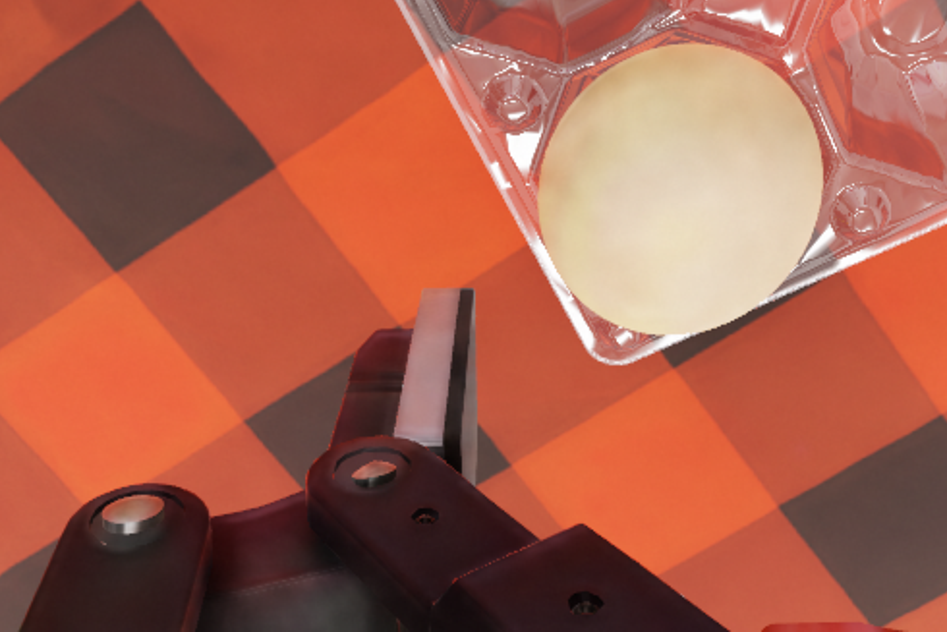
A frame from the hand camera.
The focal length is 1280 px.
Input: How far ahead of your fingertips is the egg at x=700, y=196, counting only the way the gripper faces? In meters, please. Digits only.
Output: 0.015
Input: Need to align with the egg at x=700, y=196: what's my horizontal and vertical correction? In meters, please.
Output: left by 0.008, up by 0.012
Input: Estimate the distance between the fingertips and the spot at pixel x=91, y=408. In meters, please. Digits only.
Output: 0.159
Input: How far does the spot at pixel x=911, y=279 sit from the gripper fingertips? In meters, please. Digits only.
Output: 0.096
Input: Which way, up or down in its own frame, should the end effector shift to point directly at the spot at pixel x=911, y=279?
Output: down
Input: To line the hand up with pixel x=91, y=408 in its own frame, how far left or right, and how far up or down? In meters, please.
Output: left by 0.123, down by 0.061
